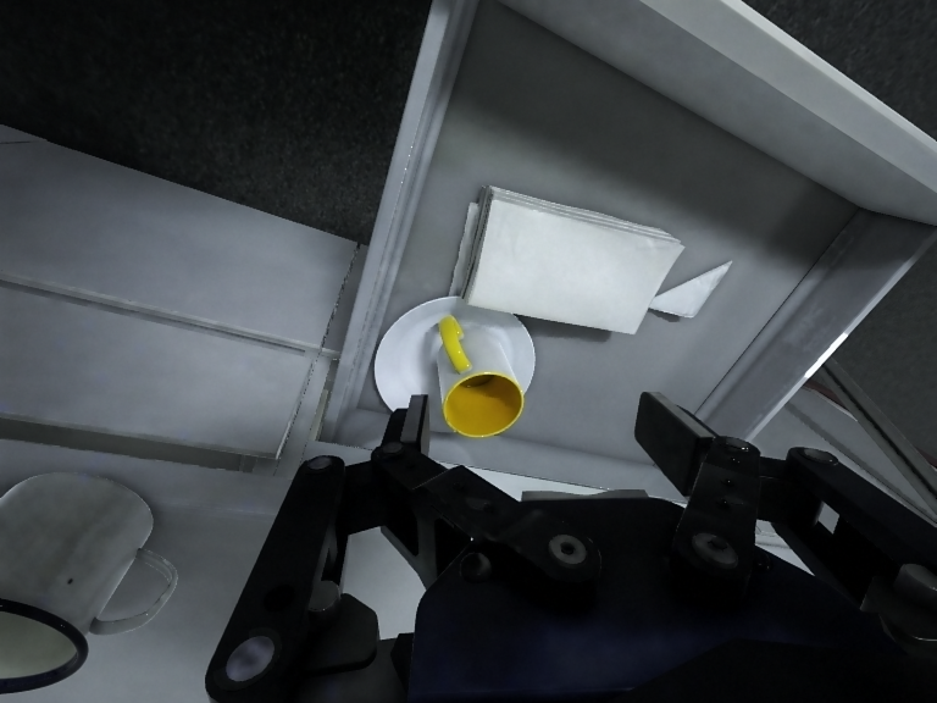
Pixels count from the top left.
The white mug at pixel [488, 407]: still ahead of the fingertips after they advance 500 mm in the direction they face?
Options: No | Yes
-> No
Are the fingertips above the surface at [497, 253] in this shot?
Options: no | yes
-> no
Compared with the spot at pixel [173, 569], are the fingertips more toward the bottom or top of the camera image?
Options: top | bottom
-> top
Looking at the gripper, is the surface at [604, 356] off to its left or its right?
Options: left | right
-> right
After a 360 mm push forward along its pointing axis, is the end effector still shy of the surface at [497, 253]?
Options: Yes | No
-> No
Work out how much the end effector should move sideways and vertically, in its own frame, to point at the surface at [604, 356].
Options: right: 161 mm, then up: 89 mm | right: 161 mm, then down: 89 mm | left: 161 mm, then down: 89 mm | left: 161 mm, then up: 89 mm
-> right: 161 mm, then down: 89 mm
